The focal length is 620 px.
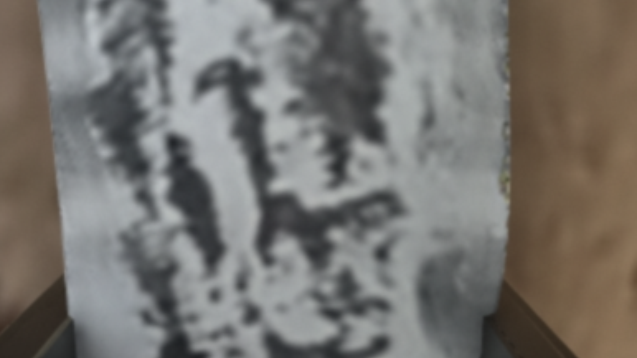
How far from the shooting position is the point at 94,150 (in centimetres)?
7.7

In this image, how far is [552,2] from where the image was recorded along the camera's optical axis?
10.9cm

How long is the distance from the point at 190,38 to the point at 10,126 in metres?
0.049

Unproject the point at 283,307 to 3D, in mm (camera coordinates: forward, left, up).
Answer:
(82, 5, -17)

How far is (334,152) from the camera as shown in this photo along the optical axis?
7.9cm

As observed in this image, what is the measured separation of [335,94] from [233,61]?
0.044ft

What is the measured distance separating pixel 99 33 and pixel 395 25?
0.118ft

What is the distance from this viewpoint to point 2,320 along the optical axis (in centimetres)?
11.3

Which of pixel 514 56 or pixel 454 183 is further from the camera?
pixel 514 56

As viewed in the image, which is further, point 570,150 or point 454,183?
point 570,150

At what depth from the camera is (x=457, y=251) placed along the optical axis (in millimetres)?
83

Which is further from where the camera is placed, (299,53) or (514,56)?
(514,56)

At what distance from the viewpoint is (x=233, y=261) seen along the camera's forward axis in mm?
81

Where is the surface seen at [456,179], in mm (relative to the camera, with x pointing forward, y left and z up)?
(81, -18, 0)

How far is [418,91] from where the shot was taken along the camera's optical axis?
0.078 metres

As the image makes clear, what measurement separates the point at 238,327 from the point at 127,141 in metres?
0.029

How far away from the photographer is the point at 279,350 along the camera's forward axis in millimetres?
83

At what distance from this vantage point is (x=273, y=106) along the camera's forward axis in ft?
0.254

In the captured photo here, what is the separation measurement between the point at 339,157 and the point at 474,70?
2.0 cm

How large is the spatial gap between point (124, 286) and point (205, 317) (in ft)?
0.038

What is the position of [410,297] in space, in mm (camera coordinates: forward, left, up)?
(83, -12, -16)
